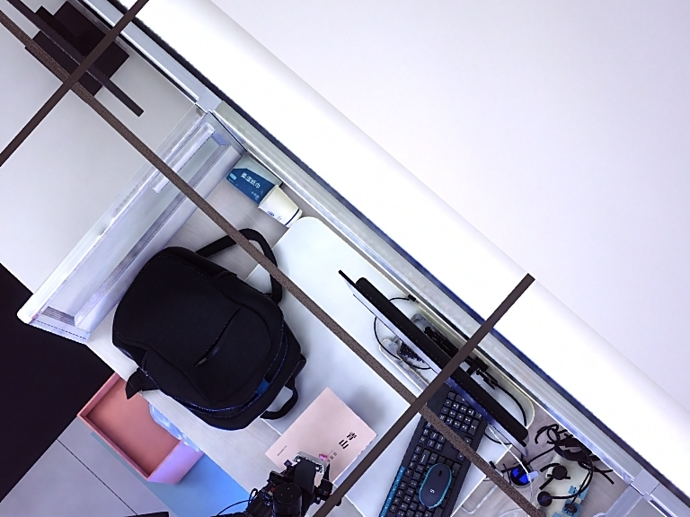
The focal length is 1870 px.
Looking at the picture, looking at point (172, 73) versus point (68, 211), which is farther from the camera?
point (68, 211)

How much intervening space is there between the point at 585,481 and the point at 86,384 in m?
1.675

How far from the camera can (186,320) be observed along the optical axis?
4.384 metres

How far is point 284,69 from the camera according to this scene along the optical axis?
239.5 cm

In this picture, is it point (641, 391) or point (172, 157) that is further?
point (172, 157)

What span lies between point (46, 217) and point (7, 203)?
0.107m

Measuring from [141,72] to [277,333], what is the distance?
786 mm

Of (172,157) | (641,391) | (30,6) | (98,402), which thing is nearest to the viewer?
(641,391)

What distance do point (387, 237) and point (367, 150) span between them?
165.1 centimetres

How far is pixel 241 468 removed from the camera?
4.444 m

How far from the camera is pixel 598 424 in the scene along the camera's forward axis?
163.73 inches

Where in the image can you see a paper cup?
[275,205]

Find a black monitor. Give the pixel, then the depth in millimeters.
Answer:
[397,326], 3967 millimeters

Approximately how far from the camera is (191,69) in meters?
4.369

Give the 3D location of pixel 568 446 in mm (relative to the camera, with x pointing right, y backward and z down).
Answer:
(514, -4299, 434)

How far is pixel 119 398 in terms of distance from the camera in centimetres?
498.7

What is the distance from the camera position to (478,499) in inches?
171.58

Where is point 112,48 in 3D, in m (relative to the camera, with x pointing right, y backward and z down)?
(-0.576, -4.629, -0.523)

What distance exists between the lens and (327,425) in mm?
4287

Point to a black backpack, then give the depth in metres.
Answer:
(221,317), 4.350 metres
